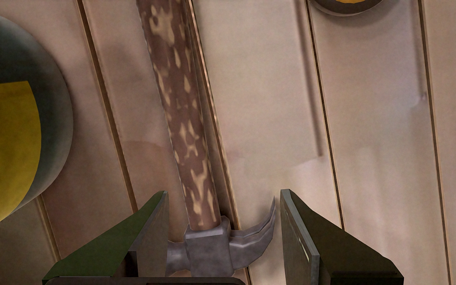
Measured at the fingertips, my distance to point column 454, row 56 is 21 cm.
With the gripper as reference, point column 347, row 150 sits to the right.
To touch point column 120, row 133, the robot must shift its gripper 8 cm to the left, 1 cm up and 13 cm forward.
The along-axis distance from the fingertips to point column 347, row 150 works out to 12 cm.
